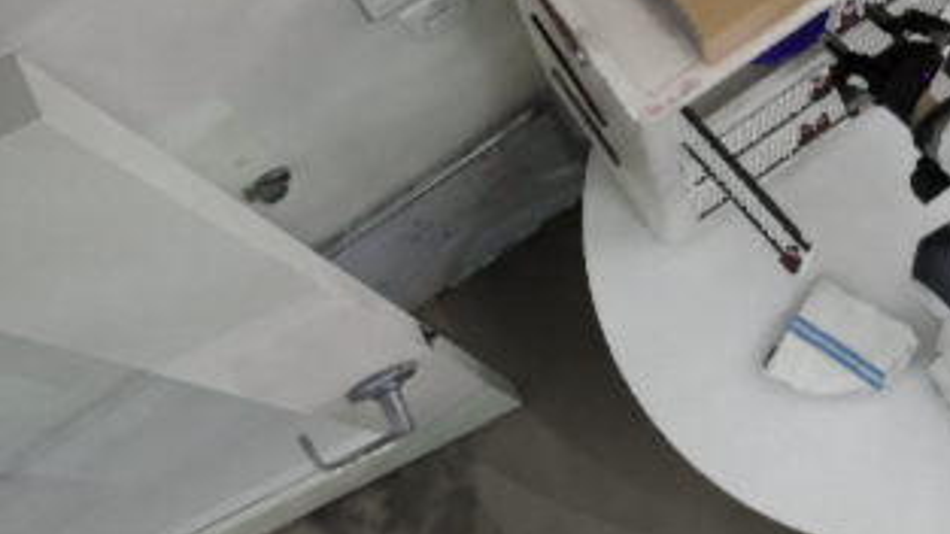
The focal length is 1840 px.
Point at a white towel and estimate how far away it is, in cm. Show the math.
Position in the image: (833, 359)
Edge pixels: (792, 322), (891, 382)
Apparent span = √((891 - 792)² + (382 - 322)²) = 116 px
Real span ≈ 15.4 cm
Depth = focal length × real span / apparent span = 1840 × 15.4 / 116 = 244.3 cm
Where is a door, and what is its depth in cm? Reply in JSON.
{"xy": [116, 395], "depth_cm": 172.6}
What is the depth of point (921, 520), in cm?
243.8
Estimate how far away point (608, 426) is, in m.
3.194
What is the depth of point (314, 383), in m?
2.040
